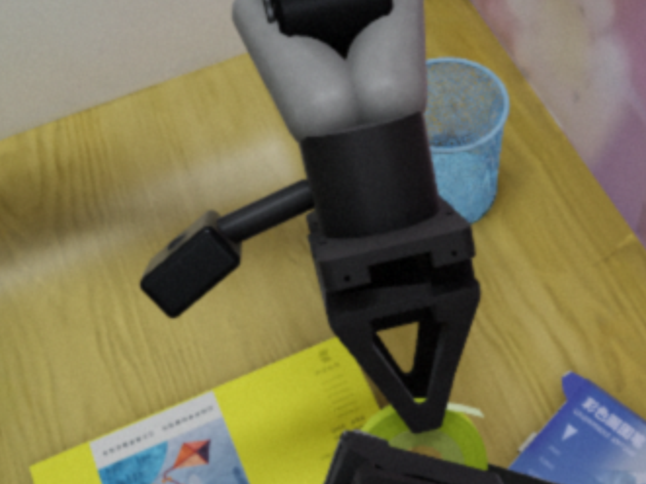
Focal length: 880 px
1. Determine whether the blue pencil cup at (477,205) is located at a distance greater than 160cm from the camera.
nope
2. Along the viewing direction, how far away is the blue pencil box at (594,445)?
57.6cm
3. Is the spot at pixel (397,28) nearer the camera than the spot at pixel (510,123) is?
yep
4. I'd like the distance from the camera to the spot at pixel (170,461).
61.2cm
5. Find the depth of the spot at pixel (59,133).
81.0cm
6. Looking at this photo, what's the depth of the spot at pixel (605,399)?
59.4cm
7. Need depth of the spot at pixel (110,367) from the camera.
67.2cm
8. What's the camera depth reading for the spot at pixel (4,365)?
68.3cm
